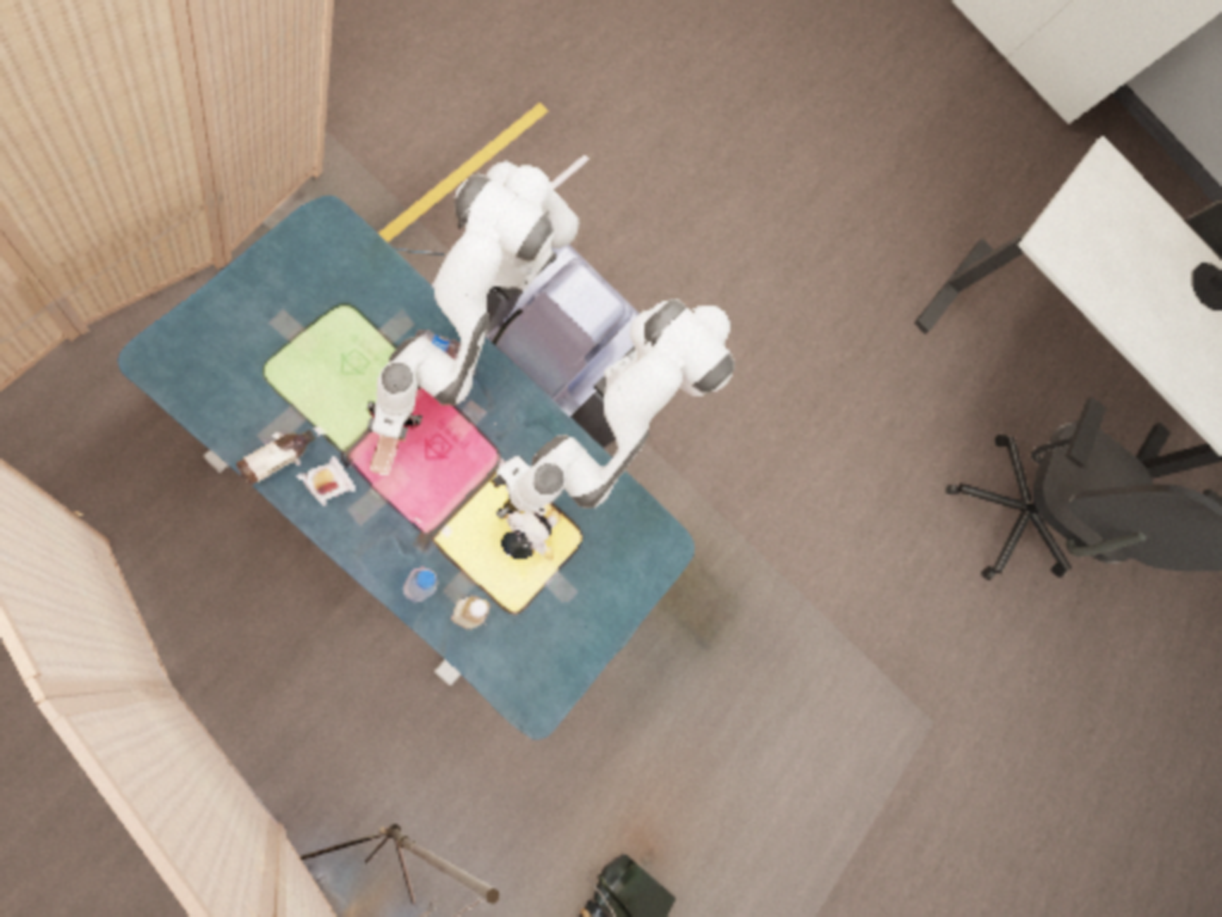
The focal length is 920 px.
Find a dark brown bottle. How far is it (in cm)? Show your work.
Position in the image: (285, 452)
Opposite edges: (239, 470), (310, 439)
Size in pixels = sqrt((310 - 239)^2 + (470 - 439)^2) = 77 px
Physical size: about 17.8 cm
Distance from the camera = focal length * physical size / size in pixels = 920 * 17.8 / 77 = 212.7 cm
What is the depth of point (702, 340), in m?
1.905
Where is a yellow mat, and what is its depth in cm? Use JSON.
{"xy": [464, 545], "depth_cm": 234.2}
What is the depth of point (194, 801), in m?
1.698
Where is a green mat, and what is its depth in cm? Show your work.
Position in the image: (342, 345)
Opposite edges: (329, 441), (341, 303)
Size in pixels = sqrt((341 - 329)^2 + (441 - 303)^2) = 139 px
Physical size: about 36.8 cm
Distance from the camera = focal length * physical size / size in pixels = 920 * 36.8 / 139 = 243.6 cm
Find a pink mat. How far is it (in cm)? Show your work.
Position in the image: (411, 485)
Opposite edges: (355, 522), (484, 409)
Size in pixels = sqrt((484 - 355)^2 + (522 - 409)^2) = 171 px
Physical size: about 44.2 cm
Distance from the camera = focal length * physical size / size in pixels = 920 * 44.2 / 171 = 237.8 cm
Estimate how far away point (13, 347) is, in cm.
262.0
